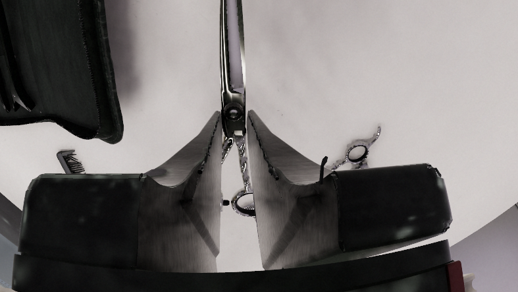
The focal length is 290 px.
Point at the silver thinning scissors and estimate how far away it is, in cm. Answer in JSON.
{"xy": [336, 166], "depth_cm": 27.0}
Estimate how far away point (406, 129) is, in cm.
25.5
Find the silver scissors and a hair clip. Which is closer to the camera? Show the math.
Silver scissors: pixel (228, 51), depth ~ 12.5 cm
Hair clip: pixel (16, 80), depth ~ 19.1 cm
Depths: 12.5 < 19.1
Answer: silver scissors
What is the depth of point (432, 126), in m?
0.255
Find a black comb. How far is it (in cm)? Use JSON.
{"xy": [65, 164], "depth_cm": 25.6}
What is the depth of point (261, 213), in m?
0.109
